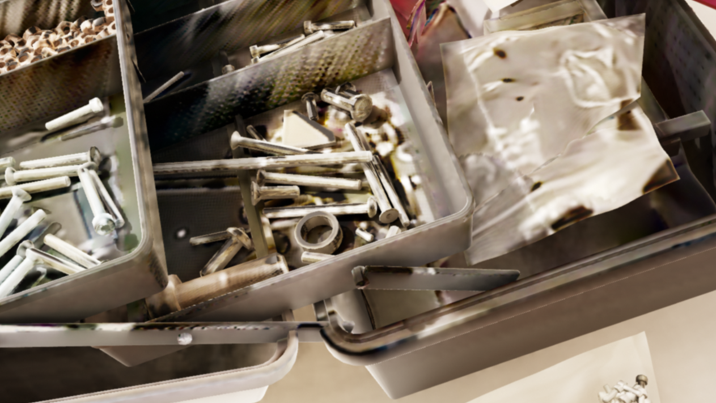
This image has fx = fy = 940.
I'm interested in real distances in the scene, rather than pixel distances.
The direct distance between the spot at (517, 50) and the spot at (436, 91) works out to 60 mm.
Of the spot at (619, 0) and the spot at (186, 382), the shallower in depth is the spot at (186, 382).
As the crow flies, the spot at (186, 382) to the spot at (619, 0) is 267 mm.
